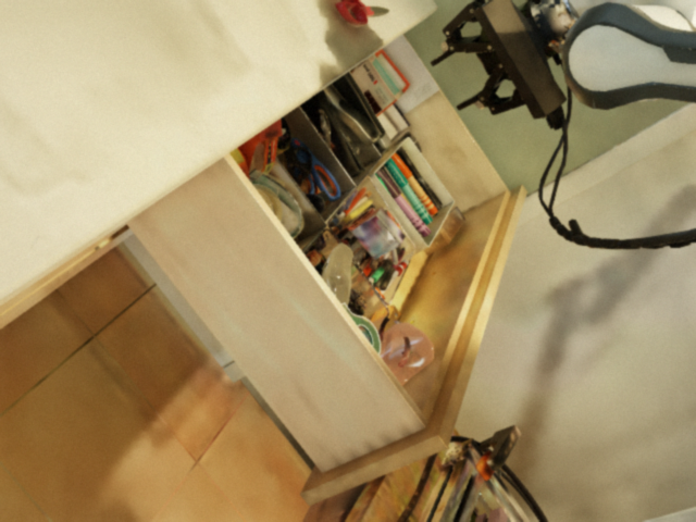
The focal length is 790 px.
What distance separates the teal marker located at (419, 209) from the camera? Answer: 138.2 cm.
How far away from the viewer does the spot at pixel (319, 266) sit? Answer: 107.7 cm.
Is the spot at pixel (683, 128) further away from the camera than the spot at pixel (52, 212)? Answer: Yep.
depth of the spot at pixel (447, 468) Answer: 100.2 cm.
quick check: the spot at pixel (182, 77) or the spot at pixel (678, 275) closer to cam? Answer: The spot at pixel (182, 77).
How far away from the viewer does the spot at pixel (434, 412) sit? Answer: 88.6 cm.
